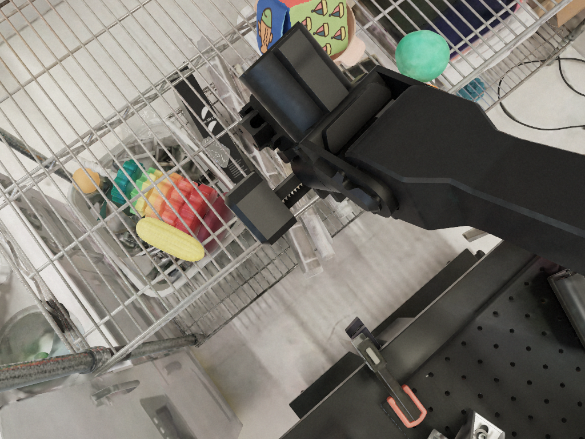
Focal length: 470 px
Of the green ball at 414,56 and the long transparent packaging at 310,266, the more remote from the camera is the long transparent packaging.
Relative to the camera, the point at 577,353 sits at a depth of 52 centimeters.
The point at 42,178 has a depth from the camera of 64 centimeters.
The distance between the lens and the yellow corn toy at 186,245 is 57 centimeters.
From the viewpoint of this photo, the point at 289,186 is 43 centimeters away.
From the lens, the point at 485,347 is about 52 centimeters away.
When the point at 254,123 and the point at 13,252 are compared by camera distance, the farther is the point at 13,252.
